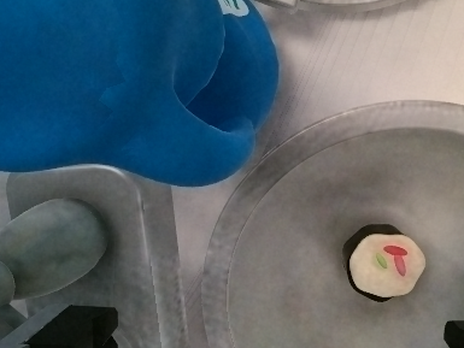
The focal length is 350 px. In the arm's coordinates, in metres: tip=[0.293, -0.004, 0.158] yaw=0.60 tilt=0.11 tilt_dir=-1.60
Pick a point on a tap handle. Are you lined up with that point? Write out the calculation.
Tap handle: pixel (48, 229)
Spot straight below the gripper: (293, 211)
Error right in the image ≈ -0.071 m
Error up in the image ≈ 0.016 m (as if seen from straight overhead; perspective puts the point's pixel below the landing spot)
Image right, in the arm's axes = (cos(yaw), sin(yaw)) = (cos(0.60), sin(0.60)) = (0.825, 0.565)
Image up, in the arm's axes = (-sin(yaw), cos(yaw)) = (-0.565, 0.825)
Move = error right × image right + error up × image up = -0.071 × (0.825, 0.565) + 0.016 × (-0.565, 0.825) = (-0.068, -0.027) m
Goal = tip + move = (0.293, -0.004) + (-0.068, -0.027) = (0.225, -0.031) m
Length of the move = √((-0.068)² + (-0.027)²) = 0.073 m
Lined up (within 0.02 m)? 0.073 ≥ 0.02, so no
